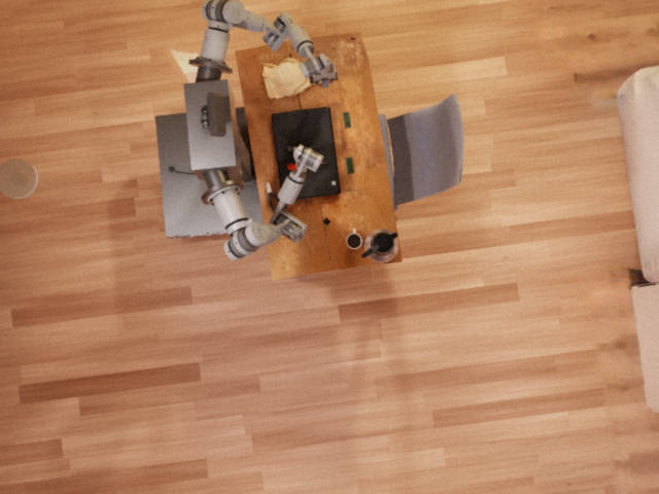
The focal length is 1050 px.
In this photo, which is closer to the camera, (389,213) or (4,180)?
(4,180)

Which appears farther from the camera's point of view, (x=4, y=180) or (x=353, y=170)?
(x=353, y=170)

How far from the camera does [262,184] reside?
4.479 metres

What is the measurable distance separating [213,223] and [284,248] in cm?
50.7

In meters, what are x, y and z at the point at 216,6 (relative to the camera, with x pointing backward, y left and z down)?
(-3.857, 0.415, -0.886)

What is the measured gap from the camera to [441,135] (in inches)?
173.99

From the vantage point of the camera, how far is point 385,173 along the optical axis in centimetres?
448.3

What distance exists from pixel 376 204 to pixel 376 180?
102mm

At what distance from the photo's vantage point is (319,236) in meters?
4.462

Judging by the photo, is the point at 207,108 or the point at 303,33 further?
the point at 303,33

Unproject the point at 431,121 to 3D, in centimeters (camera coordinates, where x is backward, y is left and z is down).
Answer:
(-449.2, -44.0, -53.7)

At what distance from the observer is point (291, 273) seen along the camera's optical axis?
445.0 centimetres

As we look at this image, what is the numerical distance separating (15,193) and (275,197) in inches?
74.49

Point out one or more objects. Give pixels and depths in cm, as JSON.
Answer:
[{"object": "cream irregular slab", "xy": [291, 74], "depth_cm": 446.9}, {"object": "steel jug", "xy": [372, 254], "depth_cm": 431.2}]

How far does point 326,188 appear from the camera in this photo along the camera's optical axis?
445.0cm

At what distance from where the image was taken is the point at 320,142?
4466mm

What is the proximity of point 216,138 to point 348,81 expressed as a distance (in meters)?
0.929

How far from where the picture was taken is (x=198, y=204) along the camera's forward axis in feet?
15.820
